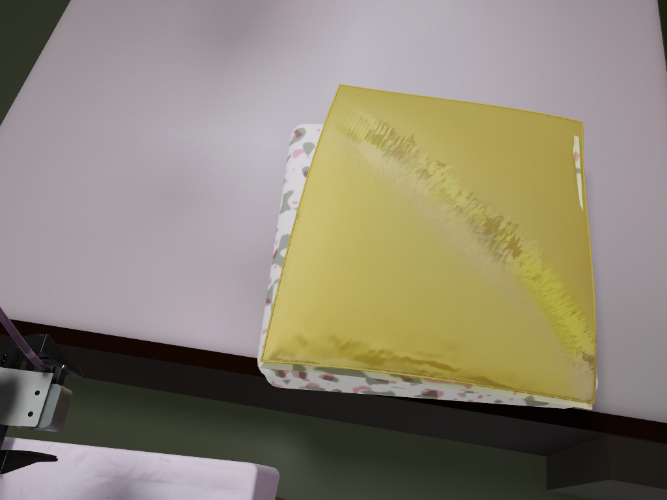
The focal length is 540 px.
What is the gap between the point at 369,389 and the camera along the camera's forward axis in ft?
3.685

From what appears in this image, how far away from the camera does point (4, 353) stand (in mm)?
564

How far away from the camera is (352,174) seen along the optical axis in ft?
3.557

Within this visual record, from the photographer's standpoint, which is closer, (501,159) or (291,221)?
(501,159)

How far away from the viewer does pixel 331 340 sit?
97.8 centimetres

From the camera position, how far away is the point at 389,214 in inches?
40.68

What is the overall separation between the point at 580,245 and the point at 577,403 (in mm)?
297

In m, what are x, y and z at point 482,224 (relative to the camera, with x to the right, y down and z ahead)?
(0.278, -0.048, 1.006)

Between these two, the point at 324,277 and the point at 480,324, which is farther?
the point at 324,277

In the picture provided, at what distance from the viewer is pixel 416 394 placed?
1.116 m

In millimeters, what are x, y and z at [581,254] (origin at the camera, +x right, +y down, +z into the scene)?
(475, 8, 1029)

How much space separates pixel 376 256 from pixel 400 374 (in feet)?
0.723

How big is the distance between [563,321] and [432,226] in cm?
28.6

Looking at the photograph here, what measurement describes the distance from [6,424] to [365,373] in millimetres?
596

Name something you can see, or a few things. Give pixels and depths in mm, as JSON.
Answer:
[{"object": "yellow pillow", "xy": [435, 276], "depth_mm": 971}]

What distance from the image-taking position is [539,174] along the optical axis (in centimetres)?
111.2

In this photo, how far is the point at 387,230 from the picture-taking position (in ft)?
3.352

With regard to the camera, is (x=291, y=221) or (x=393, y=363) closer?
(x=393, y=363)
